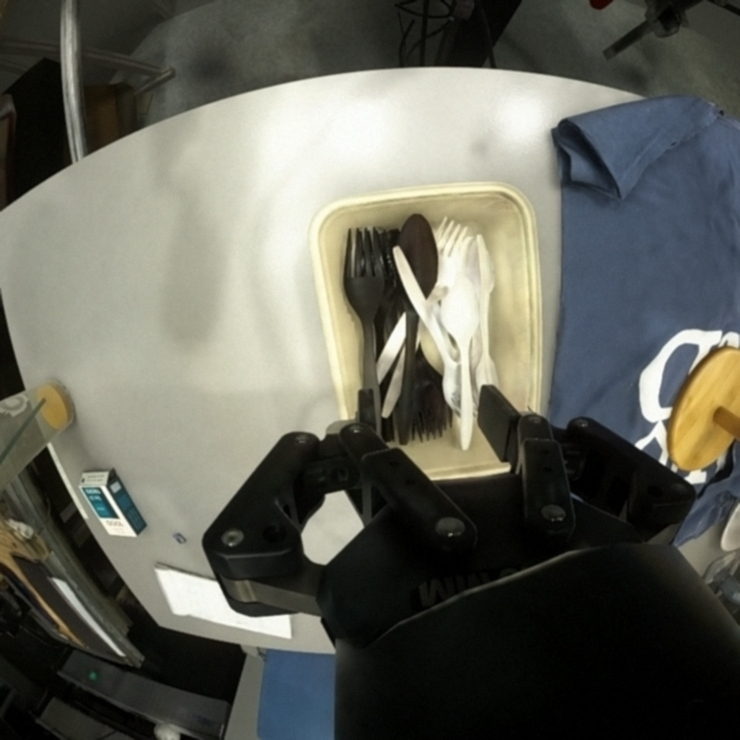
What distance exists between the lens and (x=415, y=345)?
26.0 cm

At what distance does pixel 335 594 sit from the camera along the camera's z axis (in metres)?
0.062

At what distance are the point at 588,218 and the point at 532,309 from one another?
0.364 ft

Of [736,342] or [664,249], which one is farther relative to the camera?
[736,342]

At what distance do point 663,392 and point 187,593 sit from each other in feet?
2.249

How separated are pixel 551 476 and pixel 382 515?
0.046m

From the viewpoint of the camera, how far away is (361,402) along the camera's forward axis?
0.149 meters

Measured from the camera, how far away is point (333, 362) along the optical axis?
24.6 cm

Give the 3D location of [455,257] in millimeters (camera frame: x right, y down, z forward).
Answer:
(63, -83, 253)

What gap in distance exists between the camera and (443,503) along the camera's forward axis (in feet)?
0.258

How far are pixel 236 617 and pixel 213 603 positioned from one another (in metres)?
0.043

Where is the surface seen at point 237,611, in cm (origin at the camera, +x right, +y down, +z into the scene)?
(-3.5, 6.3, 7.5)

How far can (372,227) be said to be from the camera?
0.246m

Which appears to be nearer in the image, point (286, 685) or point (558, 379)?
point (558, 379)

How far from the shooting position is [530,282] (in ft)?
0.741

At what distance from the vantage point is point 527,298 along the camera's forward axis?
0.765 feet

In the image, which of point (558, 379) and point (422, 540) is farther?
point (558, 379)
